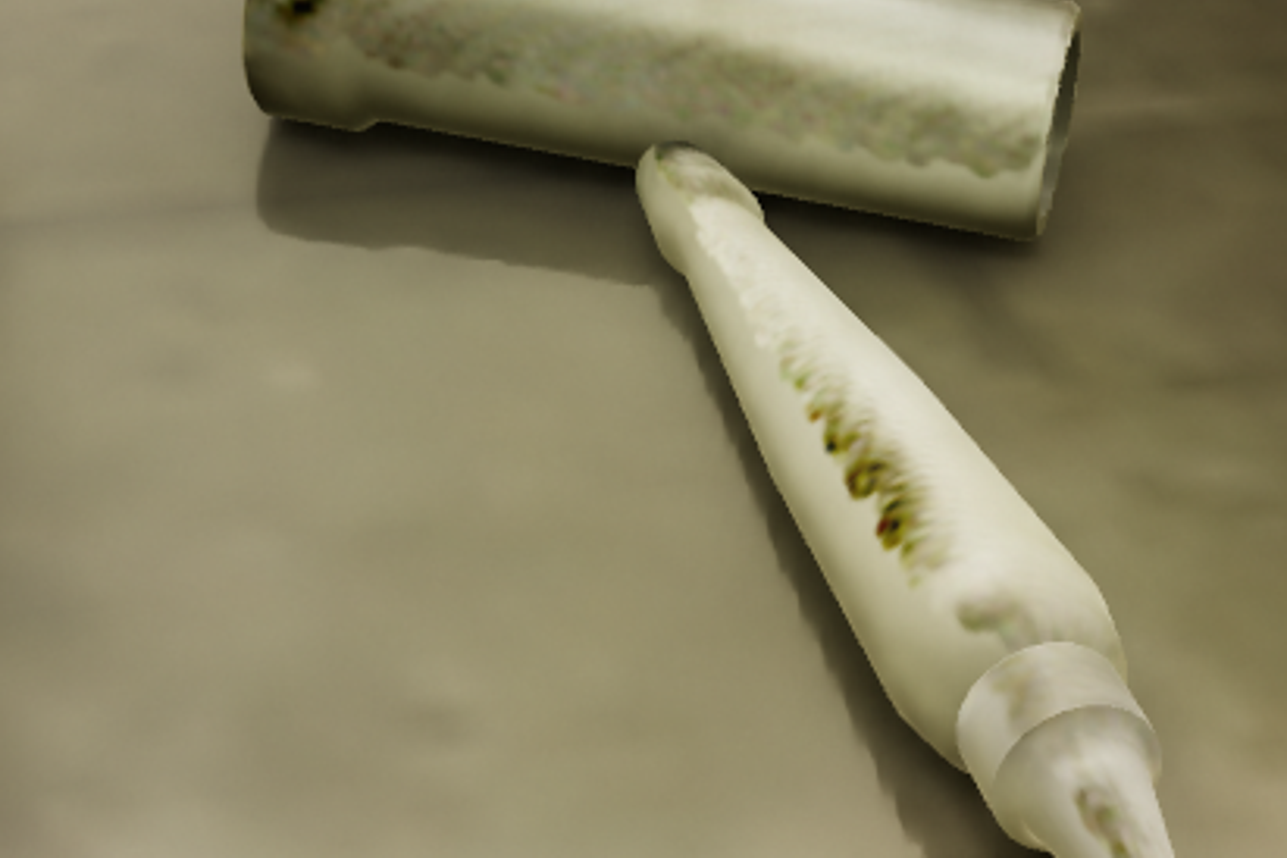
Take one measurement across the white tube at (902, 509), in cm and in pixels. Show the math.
True span ≈ 1.6 cm
Edges: (826, 575), (976, 446)
Apparent span = √((976 - 826)² + (575 - 446)²) = 198 px
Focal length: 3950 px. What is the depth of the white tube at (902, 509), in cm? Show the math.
Depth = focal length · true span / apparent span = 3950 · 1.6 / 198 = 31.9 cm
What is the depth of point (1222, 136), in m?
0.397
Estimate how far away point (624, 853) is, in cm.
29.4
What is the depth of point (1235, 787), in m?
0.304
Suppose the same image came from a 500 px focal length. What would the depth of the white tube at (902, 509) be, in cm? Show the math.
Depth = focal length · true span / apparent span = 500 · 1.6 / 198 = 4.0 cm
